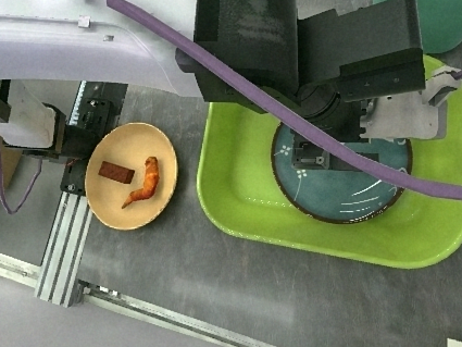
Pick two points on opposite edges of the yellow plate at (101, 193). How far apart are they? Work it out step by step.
Real span ≈ 20.1 cm
Opposite edges: (130, 123), (130, 229)
Span in the image = 229 − 123 = 106 px
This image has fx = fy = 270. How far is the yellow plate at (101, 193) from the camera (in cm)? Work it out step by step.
Distance = focal length × real span / span in the image = 270 × 20.1 / 106 = 51.2 cm
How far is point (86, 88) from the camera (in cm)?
60.2
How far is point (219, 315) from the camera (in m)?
0.435
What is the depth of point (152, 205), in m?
0.499
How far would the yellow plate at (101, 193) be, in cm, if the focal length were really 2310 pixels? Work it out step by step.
Distance = focal length × real span / span in the image = 2310 × 20.1 / 106 = 438.0 cm
